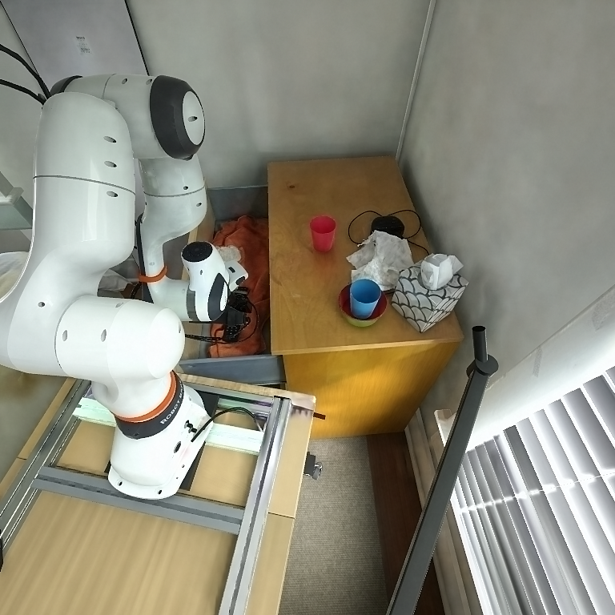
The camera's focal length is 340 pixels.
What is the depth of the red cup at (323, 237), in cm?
97.4
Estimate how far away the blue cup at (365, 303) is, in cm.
85.8
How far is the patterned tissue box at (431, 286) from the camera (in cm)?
82.6
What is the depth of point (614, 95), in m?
0.467
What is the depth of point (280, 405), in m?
0.770
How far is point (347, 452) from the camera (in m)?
1.407
